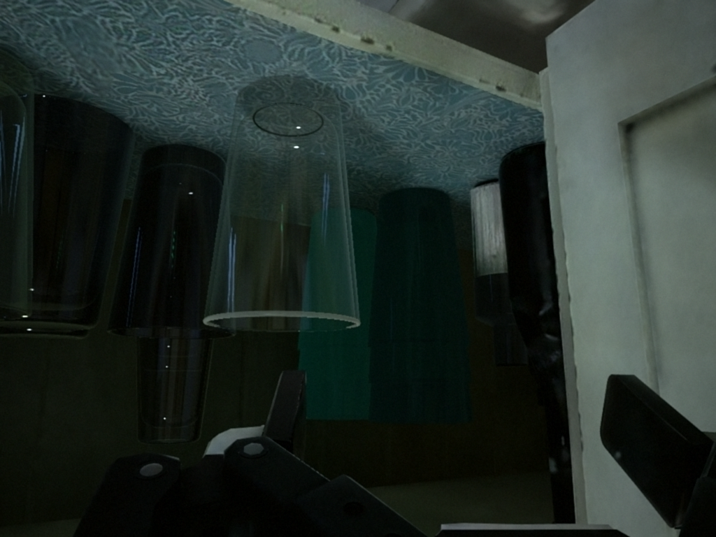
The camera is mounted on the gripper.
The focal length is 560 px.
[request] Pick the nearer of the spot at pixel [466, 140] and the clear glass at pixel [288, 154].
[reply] the clear glass at pixel [288, 154]
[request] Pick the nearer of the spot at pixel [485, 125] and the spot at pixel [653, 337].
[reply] the spot at pixel [653, 337]
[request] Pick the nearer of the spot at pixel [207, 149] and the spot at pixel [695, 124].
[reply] the spot at pixel [695, 124]
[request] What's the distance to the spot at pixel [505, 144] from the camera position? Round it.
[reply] 40 cm
